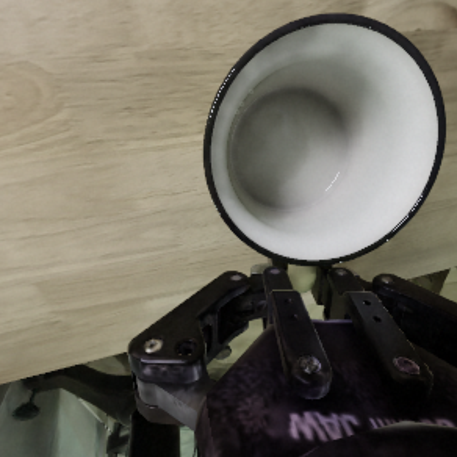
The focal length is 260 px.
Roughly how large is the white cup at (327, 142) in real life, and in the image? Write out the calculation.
Actual span ≈ 9.5 cm
Edge pixels: (241, 56), (408, 223)
Span in pixels = √((408 - 241)² + (223 - 56)²) = 236 px
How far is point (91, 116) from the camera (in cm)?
16.5
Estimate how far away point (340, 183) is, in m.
0.18
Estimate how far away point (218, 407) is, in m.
0.07
